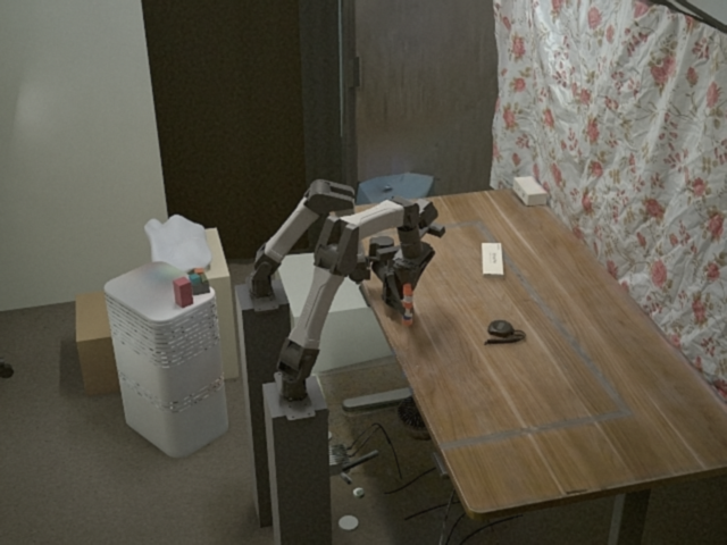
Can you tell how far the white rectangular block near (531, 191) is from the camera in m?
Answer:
Depth: 3.36 meters.
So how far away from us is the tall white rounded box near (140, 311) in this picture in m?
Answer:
Depth: 3.31 meters.
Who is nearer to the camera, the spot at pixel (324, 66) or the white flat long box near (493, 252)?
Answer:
The closer one is the white flat long box near (493, 252).
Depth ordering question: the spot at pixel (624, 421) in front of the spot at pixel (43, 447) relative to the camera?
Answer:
Yes
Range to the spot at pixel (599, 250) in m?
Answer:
It's roughly 3.02 meters from the lens.
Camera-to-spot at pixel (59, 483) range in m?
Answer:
Depth: 3.46 meters.
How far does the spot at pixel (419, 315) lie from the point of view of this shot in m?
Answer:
Looks like 2.79 meters.
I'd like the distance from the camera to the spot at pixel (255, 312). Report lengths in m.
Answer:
Estimated at 2.84 meters.
